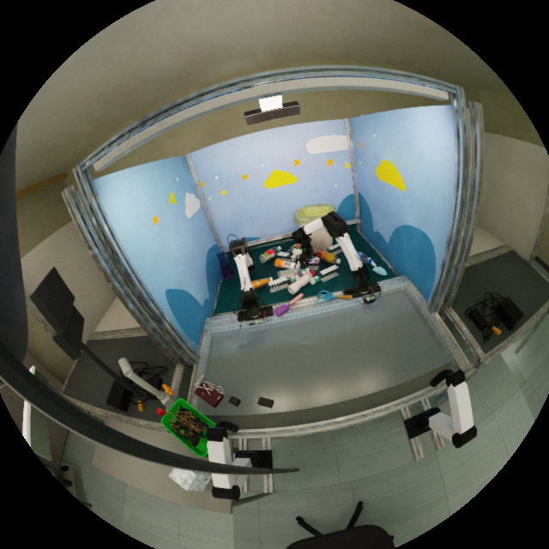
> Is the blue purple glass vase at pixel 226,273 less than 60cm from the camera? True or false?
False
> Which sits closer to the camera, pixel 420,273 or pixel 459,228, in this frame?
Pixel 459,228
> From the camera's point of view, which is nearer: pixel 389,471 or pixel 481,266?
Pixel 389,471
